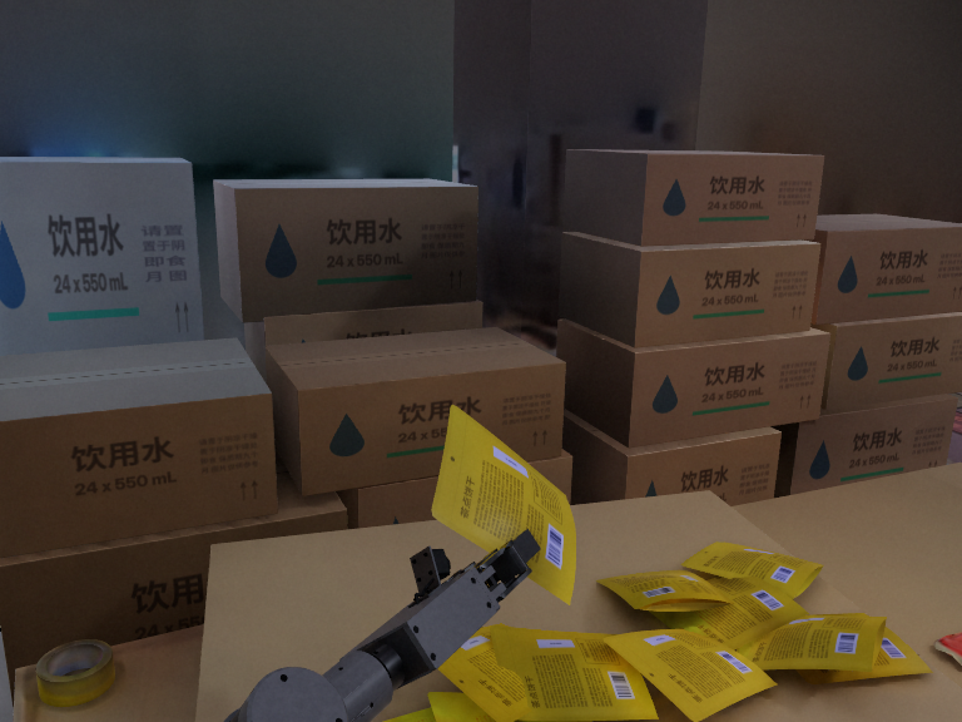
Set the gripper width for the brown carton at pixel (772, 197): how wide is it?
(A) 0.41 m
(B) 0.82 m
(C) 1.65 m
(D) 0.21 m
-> D
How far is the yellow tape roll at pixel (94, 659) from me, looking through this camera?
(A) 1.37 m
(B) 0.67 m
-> A
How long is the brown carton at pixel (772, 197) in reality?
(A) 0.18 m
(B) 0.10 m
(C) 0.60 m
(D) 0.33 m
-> C
